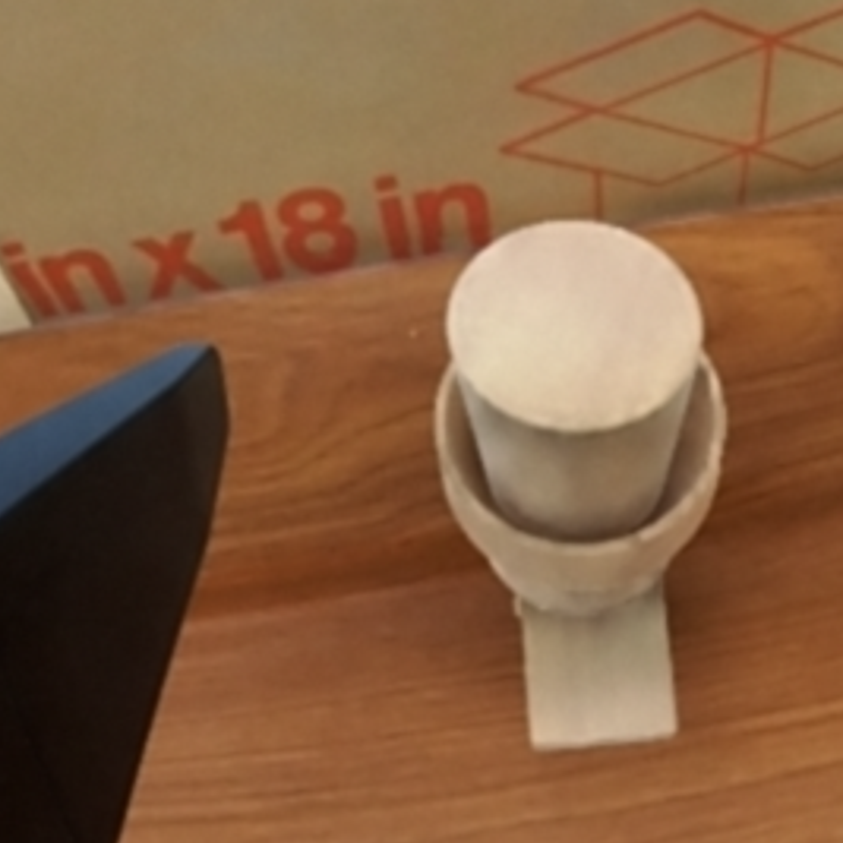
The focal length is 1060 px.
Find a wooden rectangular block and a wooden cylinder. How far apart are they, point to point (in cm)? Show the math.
Wooden rectangular block: pixel (604, 683), depth ≈ 20.1 cm
Wooden cylinder: pixel (614, 380), depth ≈ 12.3 cm
Gap across the image ≈ 6.5 cm
Depth gap = 20.1 - 12.3 = 7.8 cm
Straight-line distance = √(gap across the image² + depth gap²) = √(6.5² + 7.8²) = 10.2 cm
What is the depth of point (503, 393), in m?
0.12
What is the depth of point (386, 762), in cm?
25.1
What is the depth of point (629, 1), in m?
0.28
